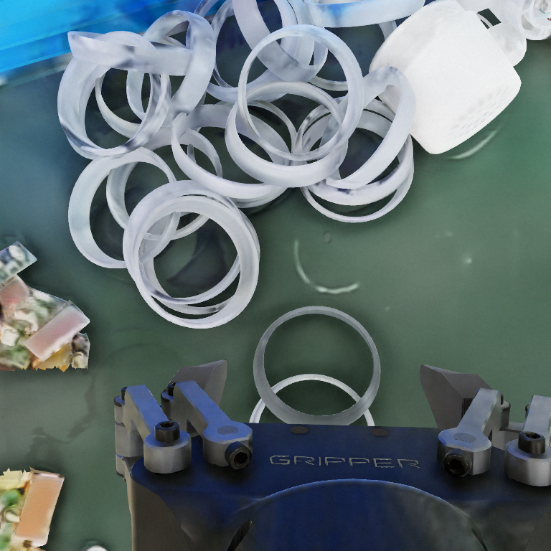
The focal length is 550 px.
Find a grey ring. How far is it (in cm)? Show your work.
Pixel: (289, 413)
Endpoints: (253, 363), (380, 366)
Size in the image = sqrt((380 - 253)**2 + (366 - 363)**2) = 127 px
Real size ~ 6.1 cm
Depth = focal length * real size / size in the image = 550 * 6.1 / 127 = 26.4 cm
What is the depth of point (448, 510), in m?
0.090
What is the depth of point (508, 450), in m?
0.116
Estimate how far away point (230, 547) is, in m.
0.095
